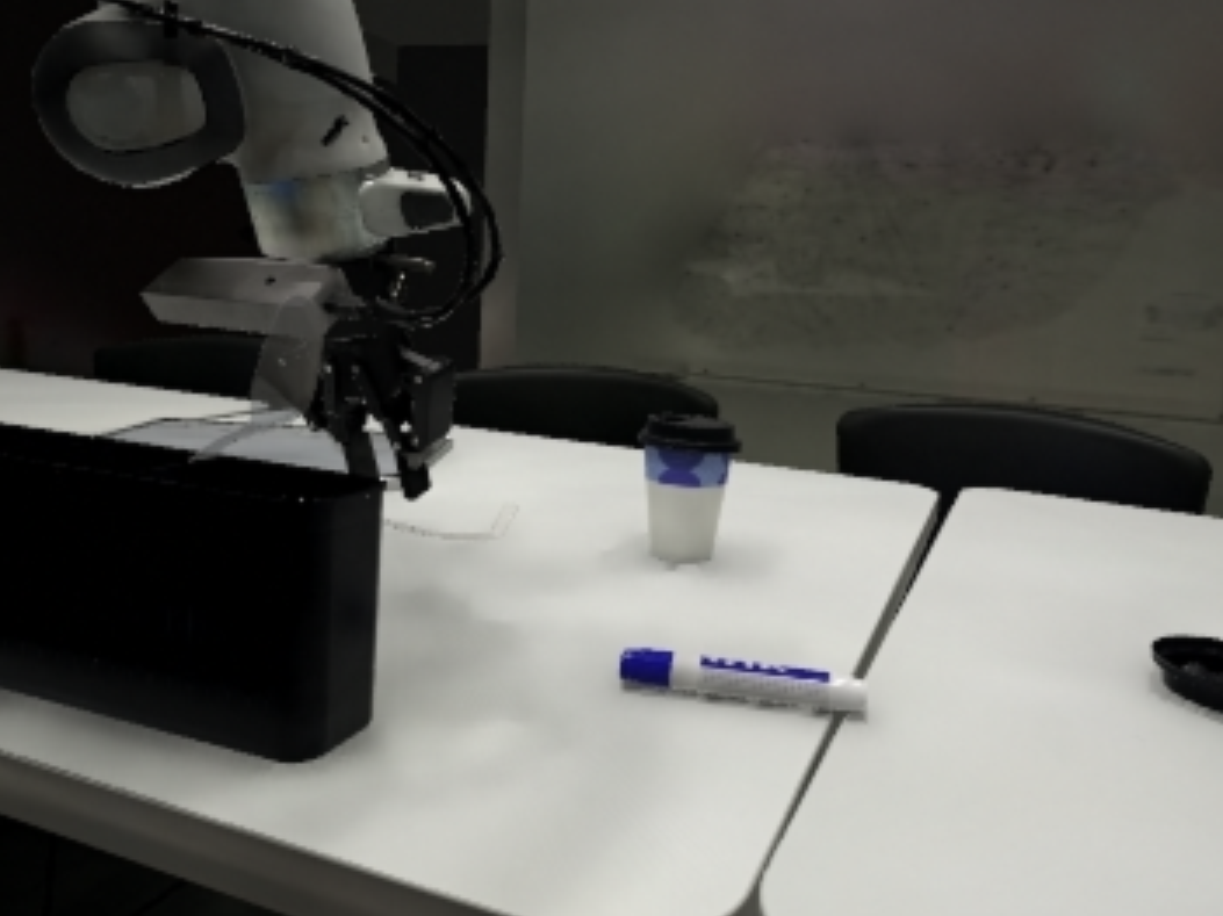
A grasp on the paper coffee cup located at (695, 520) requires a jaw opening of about 5.5 centimetres.
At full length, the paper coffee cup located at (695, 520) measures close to 8.6 centimetres.
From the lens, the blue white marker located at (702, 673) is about 50.0 centimetres away.
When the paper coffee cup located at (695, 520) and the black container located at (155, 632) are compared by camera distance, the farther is the paper coffee cup.
